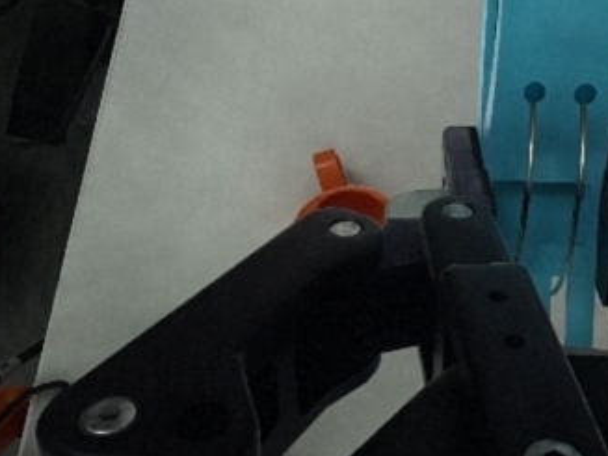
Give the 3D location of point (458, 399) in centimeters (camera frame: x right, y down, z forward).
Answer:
(1.8, 2.0, 9.3)

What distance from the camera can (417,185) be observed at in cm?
39.9

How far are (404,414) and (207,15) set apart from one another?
1.065 ft

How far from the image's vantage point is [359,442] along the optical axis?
43.2 cm

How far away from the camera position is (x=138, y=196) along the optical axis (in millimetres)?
409

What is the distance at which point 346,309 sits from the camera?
0.12 metres

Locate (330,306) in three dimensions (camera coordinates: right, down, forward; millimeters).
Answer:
(4, 12, 125)

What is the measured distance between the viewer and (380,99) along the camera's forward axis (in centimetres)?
39.1

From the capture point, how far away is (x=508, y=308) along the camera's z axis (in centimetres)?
9.6

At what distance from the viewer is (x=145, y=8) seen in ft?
1.27

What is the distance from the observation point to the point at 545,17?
4.87 inches

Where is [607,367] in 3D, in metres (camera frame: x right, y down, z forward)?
(0.038, 0.017, 0.096)

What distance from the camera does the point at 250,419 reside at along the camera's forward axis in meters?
0.09
